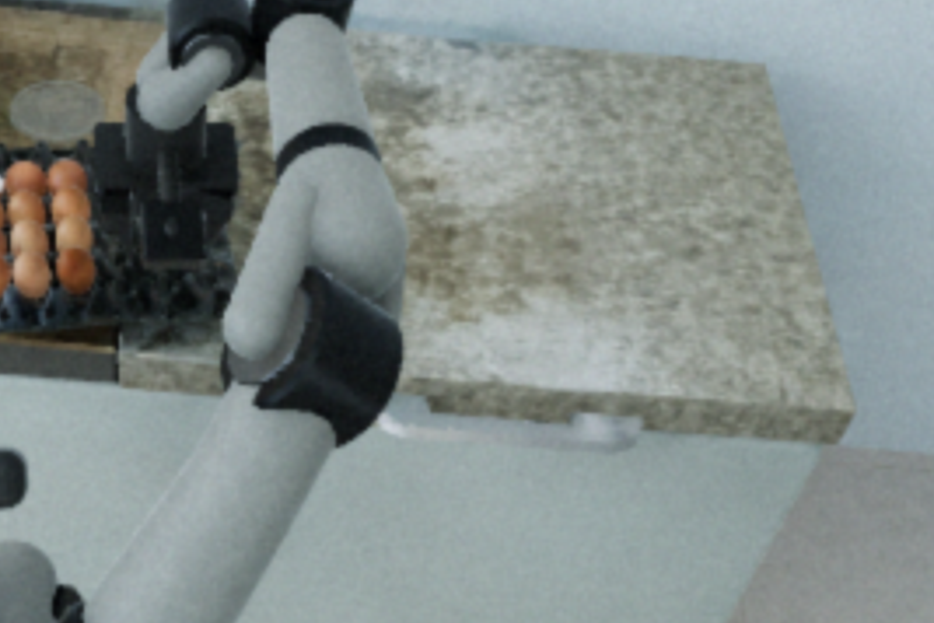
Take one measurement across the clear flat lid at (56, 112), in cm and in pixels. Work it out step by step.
Physical span: about 11.0 cm
Edges: (10, 112), (104, 112)
Span in pixels = 104 - 10 = 94 px
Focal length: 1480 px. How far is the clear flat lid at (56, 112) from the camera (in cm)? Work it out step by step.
Distance from the camera = focal length * physical span / span in pixels = 1480 * 11.0 / 94 = 173.2 cm
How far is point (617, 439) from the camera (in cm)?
152.6
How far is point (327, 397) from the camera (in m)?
0.785
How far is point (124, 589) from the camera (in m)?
0.803
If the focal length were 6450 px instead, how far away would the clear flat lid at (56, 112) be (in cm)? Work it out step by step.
Distance from the camera = focal length * physical span / span in pixels = 6450 * 11.0 / 94 = 754.8 cm
